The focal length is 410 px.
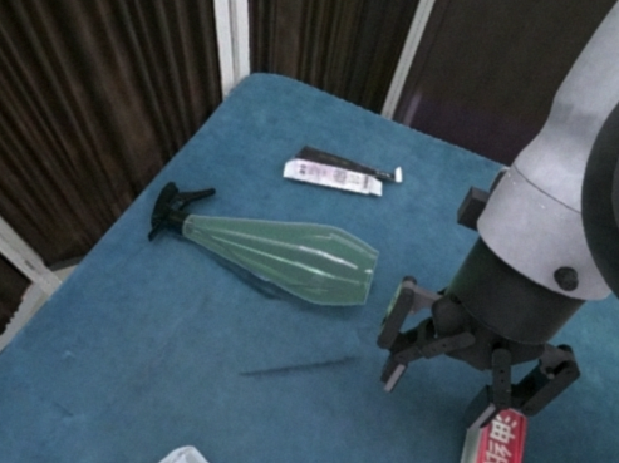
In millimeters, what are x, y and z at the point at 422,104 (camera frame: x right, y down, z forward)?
(306, -343, 1121)

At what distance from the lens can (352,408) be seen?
44.3cm

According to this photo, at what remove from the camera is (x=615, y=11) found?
0.659 feet

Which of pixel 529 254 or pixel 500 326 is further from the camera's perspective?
pixel 500 326

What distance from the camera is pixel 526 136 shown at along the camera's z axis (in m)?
1.117

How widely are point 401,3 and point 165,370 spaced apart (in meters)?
0.830

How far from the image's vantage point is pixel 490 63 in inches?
38.56

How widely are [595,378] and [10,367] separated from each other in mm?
657

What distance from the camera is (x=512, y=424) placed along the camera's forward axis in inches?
16.25

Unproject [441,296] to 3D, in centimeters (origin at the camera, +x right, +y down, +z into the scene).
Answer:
(9.9, 4.9, 30.9)

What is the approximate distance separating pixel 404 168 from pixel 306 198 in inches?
6.49

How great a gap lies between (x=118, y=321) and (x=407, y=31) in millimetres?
869

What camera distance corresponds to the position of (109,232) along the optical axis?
521mm

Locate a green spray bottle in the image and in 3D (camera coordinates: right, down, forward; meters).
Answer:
(283, 256), at (-0.028, 0.027, 0.447)

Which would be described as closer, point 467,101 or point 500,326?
point 500,326

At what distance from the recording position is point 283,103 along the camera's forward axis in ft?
2.210

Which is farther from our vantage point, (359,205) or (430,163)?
(430,163)

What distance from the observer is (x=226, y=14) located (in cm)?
62.6
